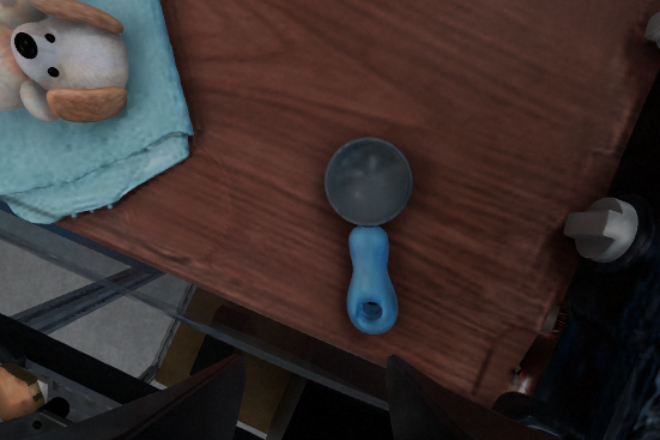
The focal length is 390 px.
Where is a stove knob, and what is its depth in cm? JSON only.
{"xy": [599, 225], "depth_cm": 15.4}
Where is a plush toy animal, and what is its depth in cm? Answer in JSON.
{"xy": [12, 38], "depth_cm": 14.5}
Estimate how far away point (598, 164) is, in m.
0.179
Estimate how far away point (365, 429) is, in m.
0.461
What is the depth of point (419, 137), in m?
0.181
